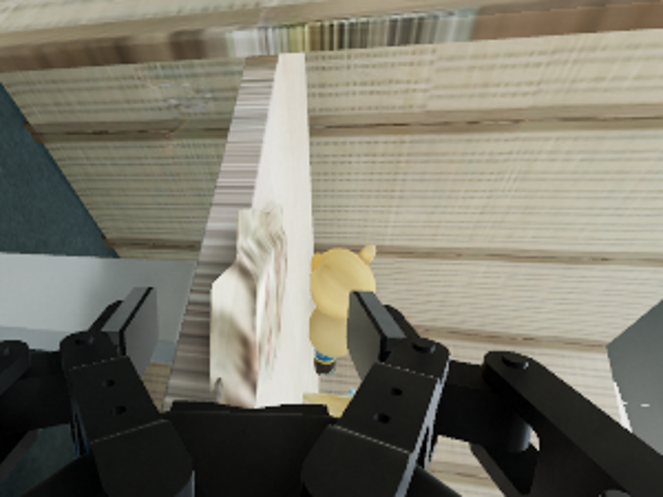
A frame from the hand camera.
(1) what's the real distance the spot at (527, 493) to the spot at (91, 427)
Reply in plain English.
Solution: 8.6 centimetres or so.
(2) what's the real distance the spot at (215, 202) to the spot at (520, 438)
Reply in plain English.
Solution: 18.7 centimetres or so.
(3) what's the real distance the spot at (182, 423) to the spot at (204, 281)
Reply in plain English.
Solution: 14.5 centimetres or so.
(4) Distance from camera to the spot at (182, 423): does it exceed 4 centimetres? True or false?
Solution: true
